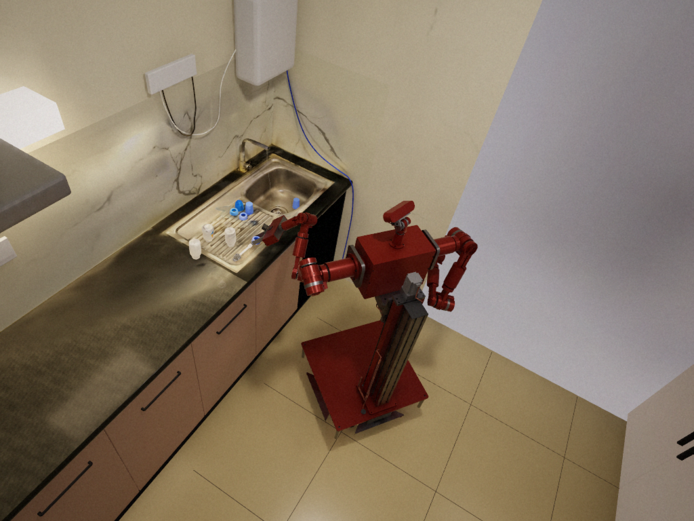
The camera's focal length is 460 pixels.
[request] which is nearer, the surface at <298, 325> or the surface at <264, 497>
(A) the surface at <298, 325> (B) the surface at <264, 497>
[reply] (B) the surface at <264, 497>
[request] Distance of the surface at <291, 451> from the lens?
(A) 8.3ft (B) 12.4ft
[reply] (A) 8.3ft
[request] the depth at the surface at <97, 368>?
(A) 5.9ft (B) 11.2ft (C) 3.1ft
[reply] (A) 5.9ft
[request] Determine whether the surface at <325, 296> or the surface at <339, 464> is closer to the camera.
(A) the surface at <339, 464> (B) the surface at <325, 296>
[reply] (A) the surface at <339, 464>
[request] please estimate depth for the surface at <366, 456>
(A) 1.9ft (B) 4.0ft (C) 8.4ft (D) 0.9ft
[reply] (C) 8.4ft
